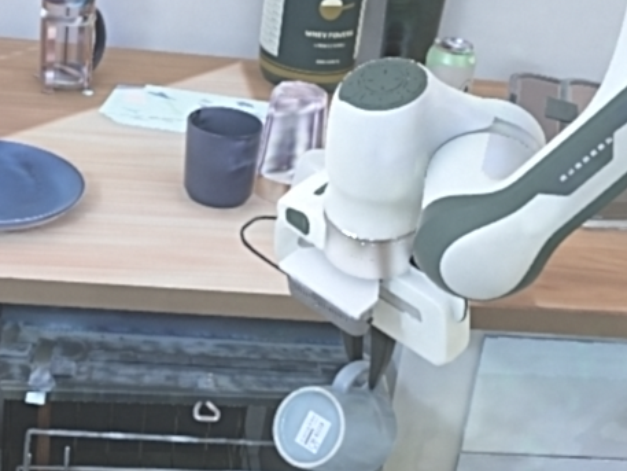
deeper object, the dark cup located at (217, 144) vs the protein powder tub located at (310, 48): The protein powder tub
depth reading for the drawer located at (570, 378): 5.7 ft
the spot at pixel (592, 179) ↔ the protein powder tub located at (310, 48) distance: 3.2 ft
